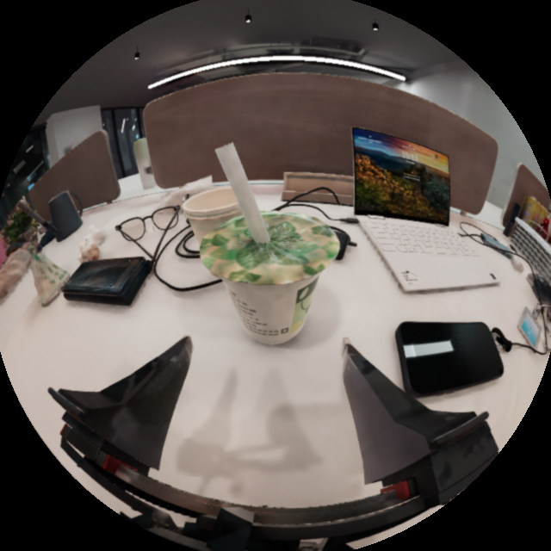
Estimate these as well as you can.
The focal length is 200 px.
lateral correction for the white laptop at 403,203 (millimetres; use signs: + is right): +280
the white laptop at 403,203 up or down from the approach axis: up
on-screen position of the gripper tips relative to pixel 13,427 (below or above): above
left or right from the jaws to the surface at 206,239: left
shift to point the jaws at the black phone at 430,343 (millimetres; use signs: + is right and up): [+161, -42]
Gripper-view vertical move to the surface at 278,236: up
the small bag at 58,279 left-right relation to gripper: left
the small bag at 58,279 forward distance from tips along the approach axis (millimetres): 101
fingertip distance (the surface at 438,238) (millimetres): 420
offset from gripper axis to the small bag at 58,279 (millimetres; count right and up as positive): [-423, -15]
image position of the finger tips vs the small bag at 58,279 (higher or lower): lower
